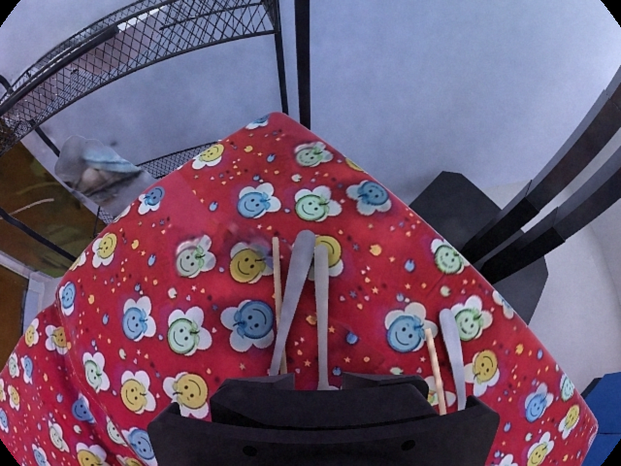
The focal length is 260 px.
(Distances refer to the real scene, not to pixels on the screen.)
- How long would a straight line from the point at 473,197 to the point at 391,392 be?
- 97.5cm
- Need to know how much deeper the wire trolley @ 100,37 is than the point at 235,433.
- 6.9cm
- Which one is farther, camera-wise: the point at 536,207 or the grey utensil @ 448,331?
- the point at 536,207
